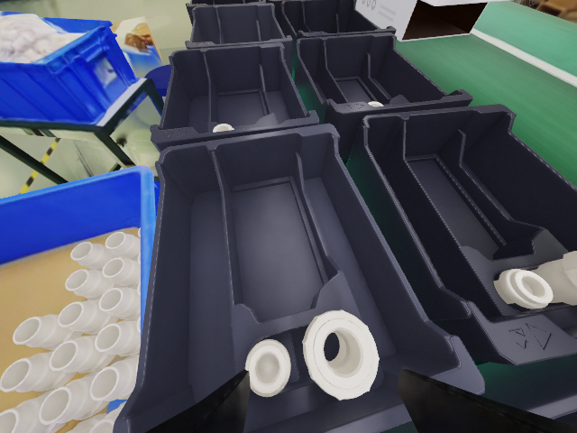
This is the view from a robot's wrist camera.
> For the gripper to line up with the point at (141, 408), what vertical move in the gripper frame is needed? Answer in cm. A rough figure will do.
down 5
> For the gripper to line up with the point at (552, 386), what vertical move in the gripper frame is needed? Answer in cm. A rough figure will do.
down 4
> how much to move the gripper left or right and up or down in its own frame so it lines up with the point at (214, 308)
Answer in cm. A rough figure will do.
left 9, down 5
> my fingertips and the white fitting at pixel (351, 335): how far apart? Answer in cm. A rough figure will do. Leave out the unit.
4
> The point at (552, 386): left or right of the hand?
right
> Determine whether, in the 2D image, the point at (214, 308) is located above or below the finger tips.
above
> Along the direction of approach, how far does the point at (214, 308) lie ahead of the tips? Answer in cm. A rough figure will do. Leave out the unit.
10
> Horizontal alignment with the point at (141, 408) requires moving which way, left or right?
left
